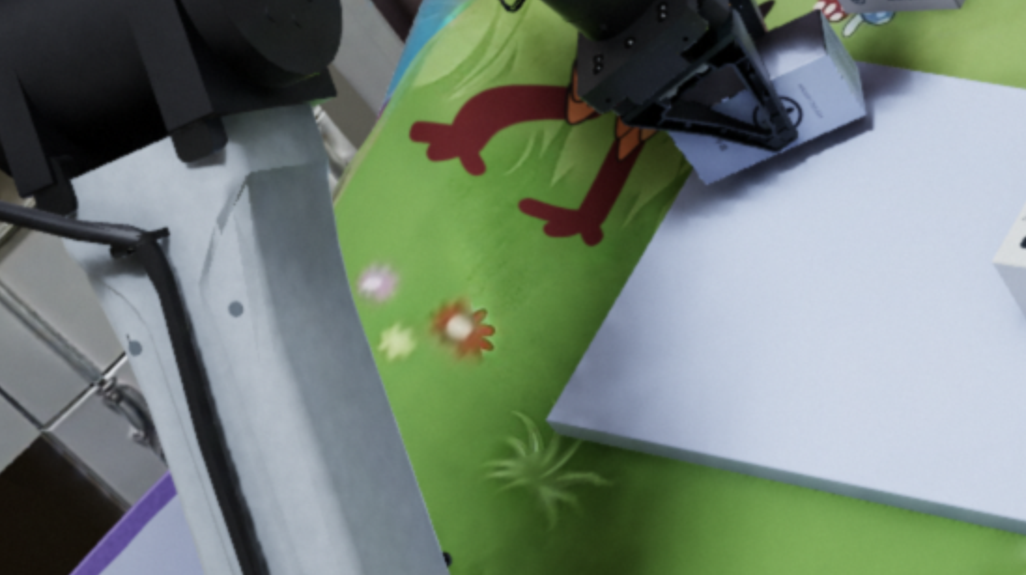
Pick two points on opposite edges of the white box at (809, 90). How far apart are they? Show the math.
Actual span ≈ 5.2 cm
Opposite edges: (781, 25), (827, 131)
Span in pixels = √((827 - 781)² + (131 - 25)²) = 116 px
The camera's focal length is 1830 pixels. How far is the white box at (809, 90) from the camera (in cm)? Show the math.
Distance = focal length × actual span / span in pixels = 1830 × 5.2 / 116 = 82.0 cm
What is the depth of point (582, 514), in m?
0.756
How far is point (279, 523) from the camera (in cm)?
46.4
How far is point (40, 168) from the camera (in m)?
0.481
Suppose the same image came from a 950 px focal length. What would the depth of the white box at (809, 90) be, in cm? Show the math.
Distance = focal length × actual span / span in pixels = 950 × 5.2 / 116 = 42.6 cm
